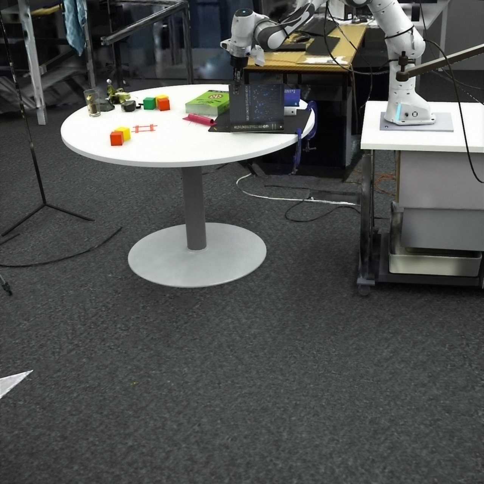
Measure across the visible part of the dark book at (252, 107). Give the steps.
Physical span ≈ 23.6 cm
Edges: (229, 108), (284, 107)
Apparent span = √((284 - 229)² + (108 - 107)²) = 55 px
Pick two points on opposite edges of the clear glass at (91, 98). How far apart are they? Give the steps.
Physical span ≈ 13.5 cm
Edges: (91, 89), (93, 116)
Apparent span = √((93 - 91)² + (116 - 89)²) = 27 px
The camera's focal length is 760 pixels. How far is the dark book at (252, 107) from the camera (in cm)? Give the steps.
Depth = focal length × physical span / apparent span = 760 × 23.6 / 55 = 326.1 cm
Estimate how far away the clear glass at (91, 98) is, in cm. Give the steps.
Depth = focal length × physical span / apparent span = 760 × 13.5 / 27 = 380.0 cm
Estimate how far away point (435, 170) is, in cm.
320.1
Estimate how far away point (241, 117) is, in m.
3.353
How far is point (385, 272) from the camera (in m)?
3.513
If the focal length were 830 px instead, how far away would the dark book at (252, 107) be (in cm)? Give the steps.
Depth = focal length × physical span / apparent span = 830 × 23.6 / 55 = 356.1 cm
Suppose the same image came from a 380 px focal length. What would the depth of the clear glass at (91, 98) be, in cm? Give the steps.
Depth = focal length × physical span / apparent span = 380 × 13.5 / 27 = 190.0 cm
